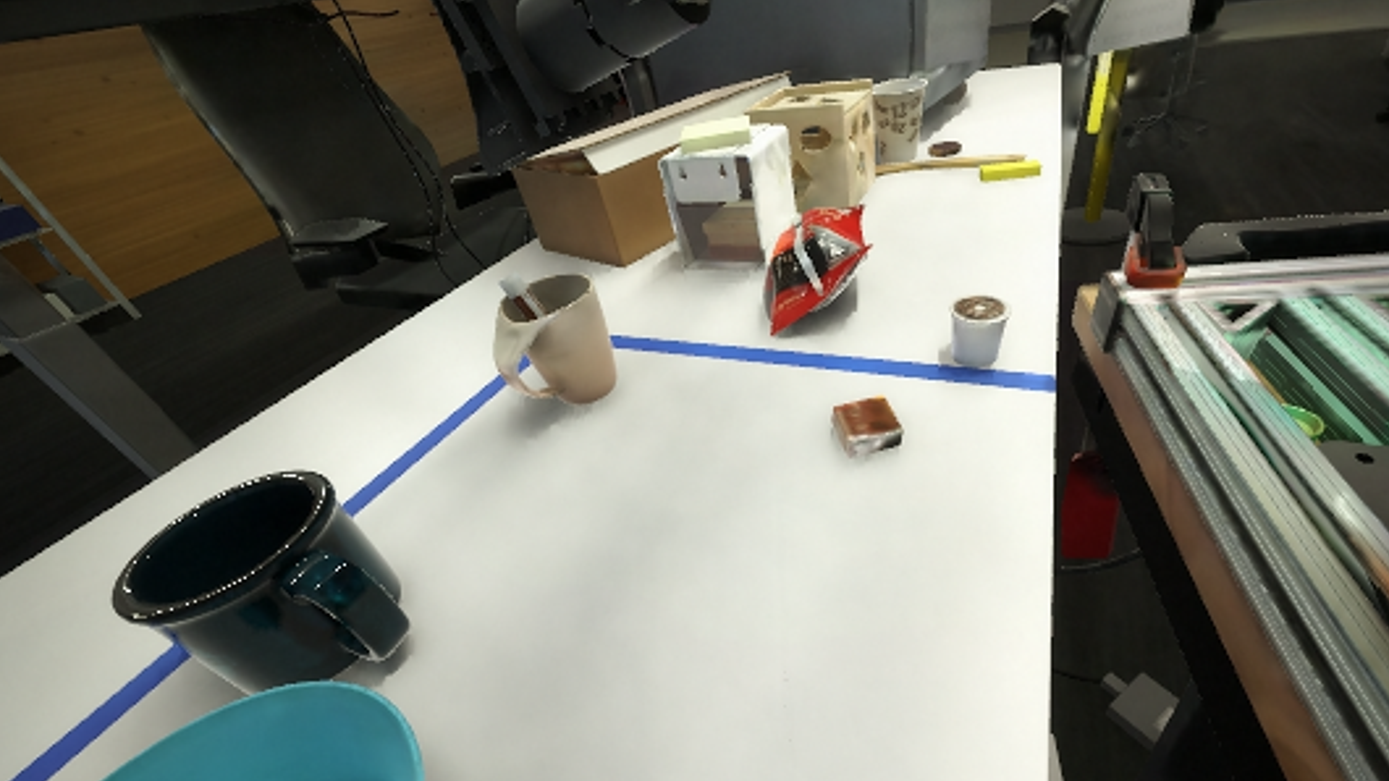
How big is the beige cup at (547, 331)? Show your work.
Real size ≈ 11.0 cm
Edge pixels: (535, 280), (565, 400)
Size in pixels = √((565 − 535)² + (400 − 280)²) = 124 px
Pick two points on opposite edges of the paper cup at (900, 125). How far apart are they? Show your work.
Real size ≈ 13.8 cm
Edge pixels: (900, 79), (900, 162)
Size in pixels = 162 − 79 = 83 px
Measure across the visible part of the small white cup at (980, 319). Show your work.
Real size ≈ 6.1 cm
Edge pixels: (980, 294), (980, 366)
Size in pixels = 366 − 294 = 72 px
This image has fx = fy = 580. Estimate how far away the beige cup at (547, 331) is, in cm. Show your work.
Distance from the camera = focal length × real size / size in pixels = 580 × 11.0 / 124 = 51.5 cm
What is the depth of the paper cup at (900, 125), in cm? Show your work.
Distance from the camera = focal length × real size / size in pixels = 580 × 13.8 / 83 = 96.4 cm
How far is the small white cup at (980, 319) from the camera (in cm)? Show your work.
Distance from the camera = focal length × real size / size in pixels = 580 × 6.1 / 72 = 49.1 cm
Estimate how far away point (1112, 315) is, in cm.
36.3
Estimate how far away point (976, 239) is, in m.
0.690
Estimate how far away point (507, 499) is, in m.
0.450
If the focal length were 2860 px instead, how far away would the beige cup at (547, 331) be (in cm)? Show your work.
Distance from the camera = focal length × real size / size in pixels = 2860 × 11.0 / 124 = 253.7 cm
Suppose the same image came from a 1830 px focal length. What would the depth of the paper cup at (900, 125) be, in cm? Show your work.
Distance from the camera = focal length × real size / size in pixels = 1830 × 13.8 / 83 = 304.3 cm
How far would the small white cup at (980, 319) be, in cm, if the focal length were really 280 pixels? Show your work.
Distance from the camera = focal length × real size / size in pixels = 280 × 6.1 / 72 = 23.7 cm
